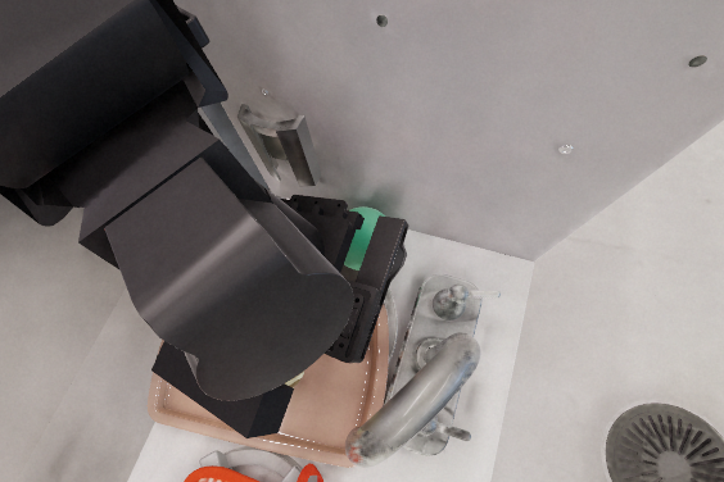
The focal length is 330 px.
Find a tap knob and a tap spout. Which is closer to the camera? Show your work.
Tap knob: at (457, 299), depth ~ 25.6 cm
Tap spout: at (446, 362), depth ~ 15.4 cm
Compare the depths: 15.4 < 25.6
Closer to the camera: tap spout
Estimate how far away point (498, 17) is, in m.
0.138
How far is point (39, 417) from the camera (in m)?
0.798
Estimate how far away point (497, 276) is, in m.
0.324
